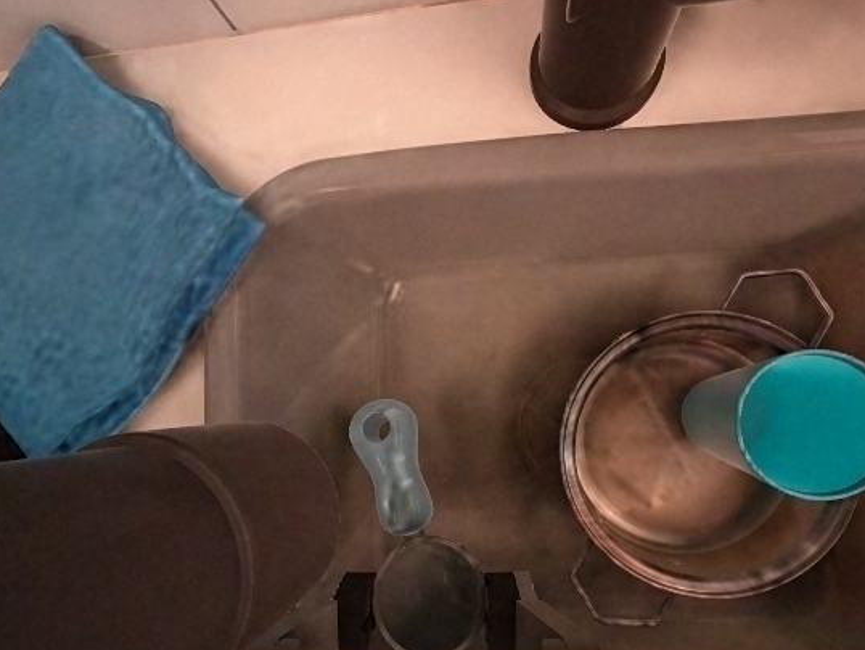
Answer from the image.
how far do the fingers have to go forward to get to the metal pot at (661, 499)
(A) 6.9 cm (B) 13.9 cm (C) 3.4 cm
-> C
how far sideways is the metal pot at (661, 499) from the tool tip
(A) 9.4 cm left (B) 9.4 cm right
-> B
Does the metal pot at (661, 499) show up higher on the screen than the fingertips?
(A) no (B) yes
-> B
